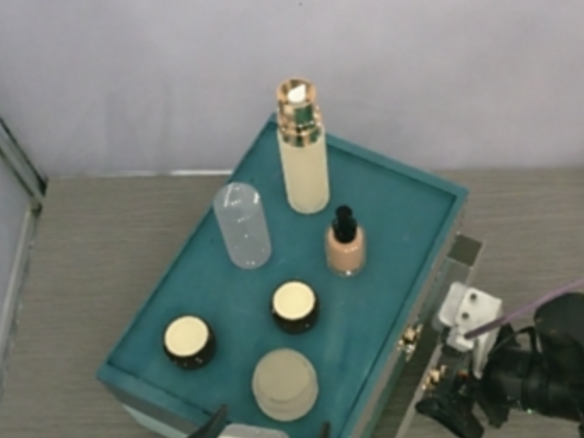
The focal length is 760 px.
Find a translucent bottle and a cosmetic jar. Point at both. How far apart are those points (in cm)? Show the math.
Translucent bottle: at (241, 224), depth ~ 65.7 cm
Cosmetic jar: at (300, 303), depth ~ 68.8 cm
Difference in the image plane ~ 8.6 cm
Depth difference = 68.8 - 65.7 = 3.1 cm
Straight-line distance = sqrt(difference in the image plane**2 + depth difference**2) = sqrt(8.6**2 + 3.1**2) = 9.1 cm
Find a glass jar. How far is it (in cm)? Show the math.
Position in the image: (297, 383)
Edge pixels: (274, 351), (296, 417)
Size in the image = sqrt((296 - 274)**2 + (417 - 351)**2) = 70 px
Actual size ~ 5.9 cm
Depth = focal length * actual size / size in the image = 760 * 5.9 / 70 = 64.1 cm
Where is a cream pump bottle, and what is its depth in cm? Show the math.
Position in the image: (307, 153)
Edge pixels: (279, 147), (324, 143)
Size in the image = sqrt((324 - 279)**2 + (147 - 143)**2) = 45 px
Actual size ~ 4.0 cm
Depth = focal length * actual size / size in the image = 760 * 4.0 / 45 = 67.6 cm
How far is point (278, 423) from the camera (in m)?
0.66
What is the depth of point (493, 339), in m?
0.69
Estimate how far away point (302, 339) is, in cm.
70.1
